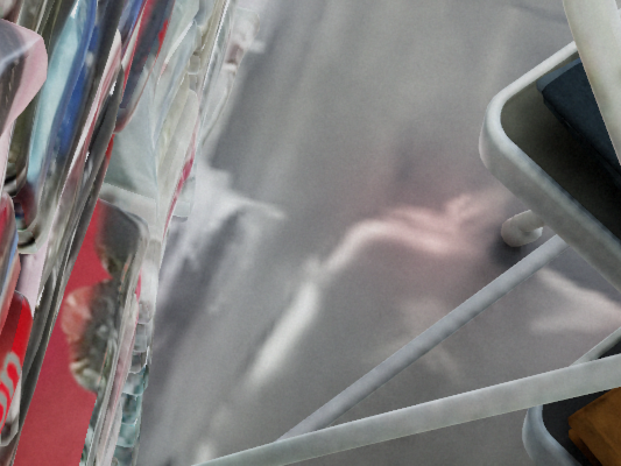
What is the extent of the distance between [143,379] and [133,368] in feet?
0.073

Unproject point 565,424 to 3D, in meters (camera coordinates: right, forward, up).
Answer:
(0.169, 1.635, -0.127)

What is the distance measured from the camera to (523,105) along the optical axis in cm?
147.9

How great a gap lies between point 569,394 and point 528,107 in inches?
7.04

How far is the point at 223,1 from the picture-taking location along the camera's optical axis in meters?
2.122

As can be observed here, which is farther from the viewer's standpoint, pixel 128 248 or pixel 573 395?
pixel 128 248

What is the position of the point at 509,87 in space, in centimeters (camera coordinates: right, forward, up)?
(12.0, 148.7, 8.7)

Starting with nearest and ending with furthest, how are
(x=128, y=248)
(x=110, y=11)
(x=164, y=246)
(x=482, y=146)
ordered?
(x=110, y=11) < (x=482, y=146) < (x=128, y=248) < (x=164, y=246)

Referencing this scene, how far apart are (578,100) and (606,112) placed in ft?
0.458

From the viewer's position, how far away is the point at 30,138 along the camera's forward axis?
1249 mm

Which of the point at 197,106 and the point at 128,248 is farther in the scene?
the point at 197,106

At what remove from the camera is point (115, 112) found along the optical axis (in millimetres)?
1557

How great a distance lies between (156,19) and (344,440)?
33.9 cm

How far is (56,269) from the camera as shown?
4.826ft

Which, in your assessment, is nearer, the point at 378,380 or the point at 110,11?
the point at 110,11

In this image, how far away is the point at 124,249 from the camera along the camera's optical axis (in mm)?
1790

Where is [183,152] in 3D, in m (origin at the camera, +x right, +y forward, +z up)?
(-0.106, 2.073, 0.068)

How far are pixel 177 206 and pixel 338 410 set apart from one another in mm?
366

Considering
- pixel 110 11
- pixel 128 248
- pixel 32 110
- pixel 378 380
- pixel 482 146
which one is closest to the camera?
pixel 32 110

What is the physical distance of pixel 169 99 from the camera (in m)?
2.018

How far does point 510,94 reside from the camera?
1.484 meters

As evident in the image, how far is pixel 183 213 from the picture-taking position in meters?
2.310

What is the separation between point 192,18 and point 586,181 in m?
0.625
